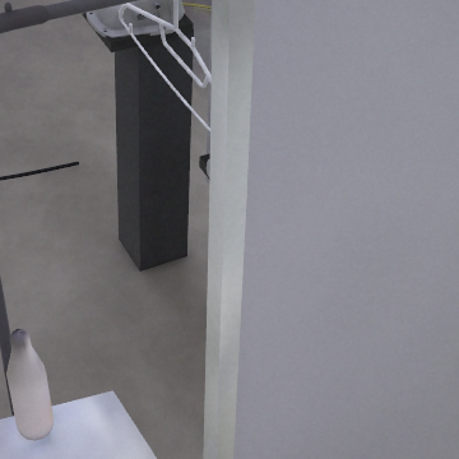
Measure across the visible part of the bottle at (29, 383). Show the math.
True size ~ 5.4 cm
Edges: (9, 388), (47, 380)
Size in pixels = sqrt((47 - 9)**2 + (388 - 380)**2) = 39 px
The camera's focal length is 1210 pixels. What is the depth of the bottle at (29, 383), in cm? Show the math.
Depth = focal length * true size / size in pixels = 1210 * 5.4 / 39 = 167.5 cm
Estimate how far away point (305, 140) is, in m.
1.327
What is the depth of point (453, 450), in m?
1.982
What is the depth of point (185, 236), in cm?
322.6
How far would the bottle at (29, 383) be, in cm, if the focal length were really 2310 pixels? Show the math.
Depth = focal length * true size / size in pixels = 2310 * 5.4 / 39 = 319.8 cm
